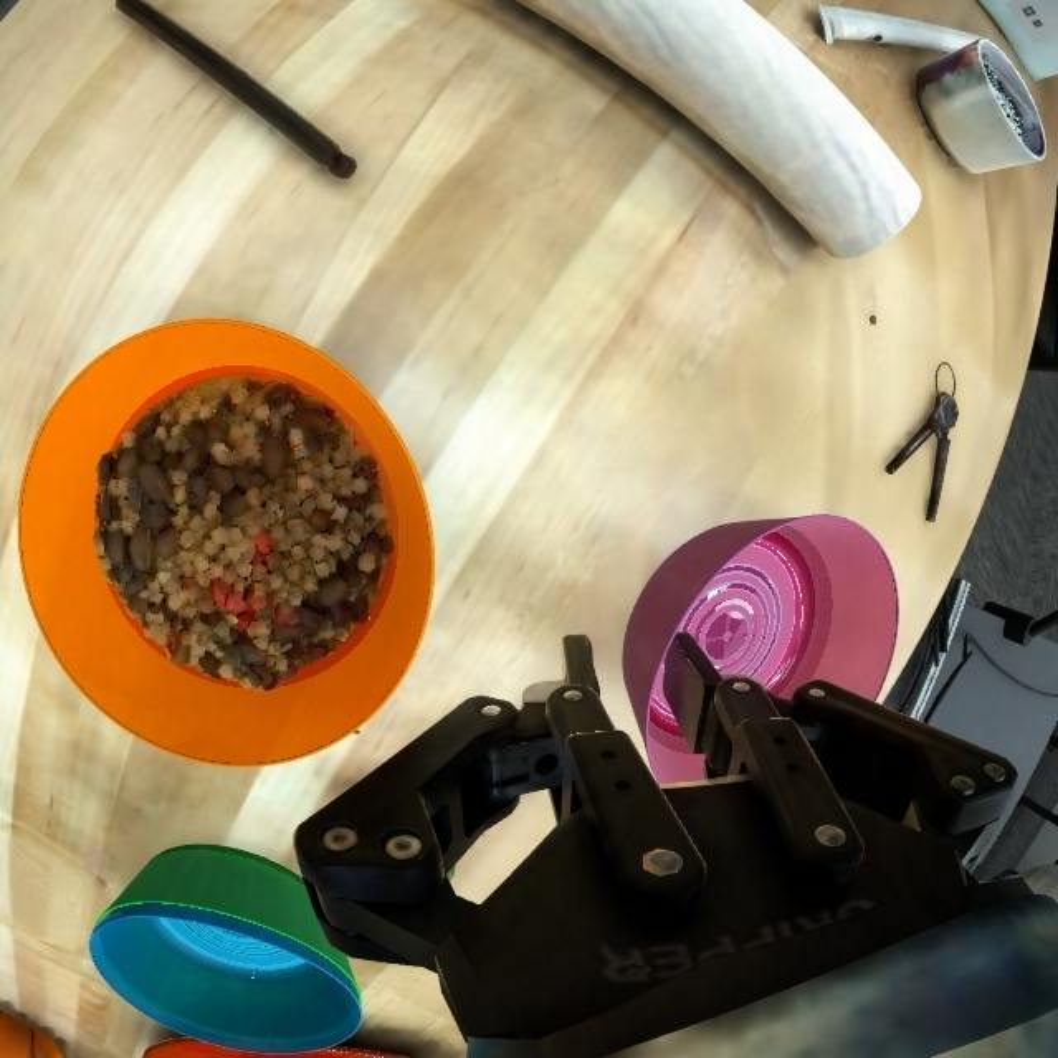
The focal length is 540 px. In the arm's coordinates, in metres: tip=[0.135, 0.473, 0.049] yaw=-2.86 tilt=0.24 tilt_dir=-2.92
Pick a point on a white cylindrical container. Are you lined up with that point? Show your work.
White cylindrical container: at (956, 106)
Going straight down, the gripper lands at: (585, 620)
Gap right in the picture ~ 0.217 m
Gap up in the picture ~ 0.270 m
Picture right, in the arm's axes = (cos(yaw), sin(yaw)) = (cos(-2.86), sin(-2.86)) = (-0.961, -0.278)
Picture up, in the arm's axes = (-sin(yaw), cos(yaw)) = (0.278, -0.961)
Move = gap right * picture right + gap up * picture up = 0.217 * (-0.961, -0.278) + 0.270 * (0.278, -0.961) = (-0.133, -0.320) m
New position = tip + move = (0.135, 0.473) + (-0.133, -0.320) = (0.002, 0.153) m
Length of the move = sqrt((-0.133)**2 + (-0.320)**2) = 0.347 m
Lined up (within 0.02 m)? 0.347 >= 0.02, so no
